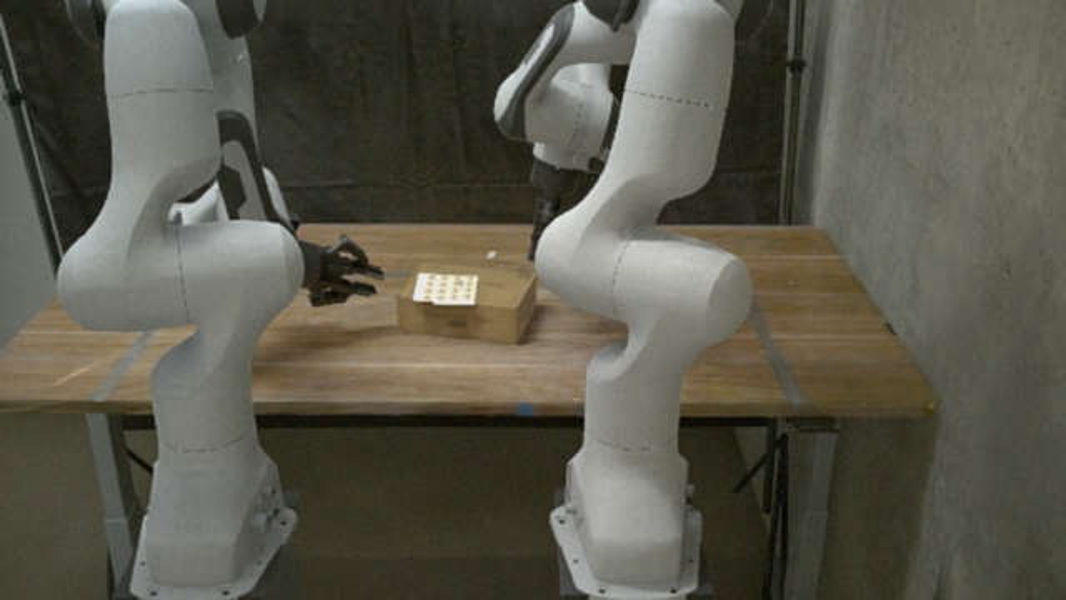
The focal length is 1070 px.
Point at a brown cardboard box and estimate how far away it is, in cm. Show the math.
Position in the image: (502, 299)
Edge pixels: (396, 295), (534, 310)
Apparent size = sqrt((534 - 396)**2 + (310 - 295)**2) = 139 px
Physical size ~ 23.8 cm
Depth = focal length * physical size / apparent size = 1070 * 23.8 / 139 = 183.2 cm
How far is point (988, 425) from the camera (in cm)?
144.5
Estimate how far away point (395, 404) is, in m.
1.598
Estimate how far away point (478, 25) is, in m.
2.103
